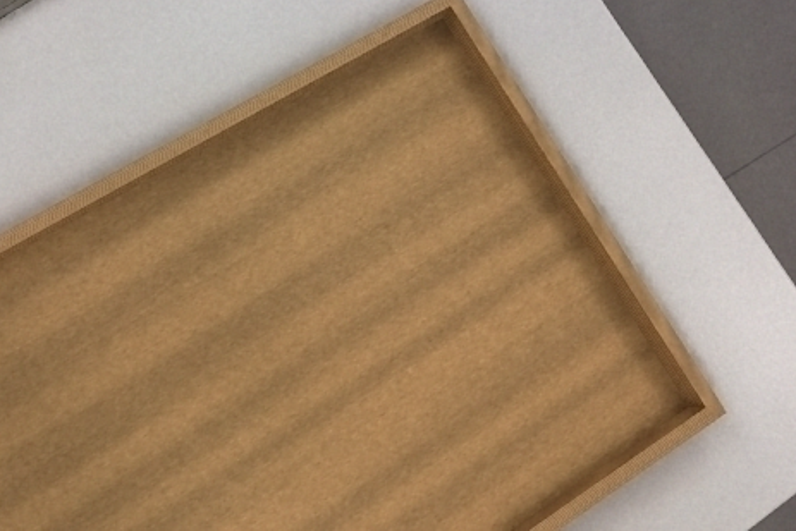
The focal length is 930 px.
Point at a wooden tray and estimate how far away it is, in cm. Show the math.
Location: (495, 83)
Edge pixels: (450, 6), (708, 410)
Size in pixels = √((708 - 450)² + (410 - 6)²) = 479 px
Actual size ≈ 24.6 cm
Depth = focal length × actual size / size in pixels = 930 × 24.6 / 479 = 47.8 cm
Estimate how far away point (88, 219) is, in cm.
46.5
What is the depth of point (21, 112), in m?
0.479
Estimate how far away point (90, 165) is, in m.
0.478
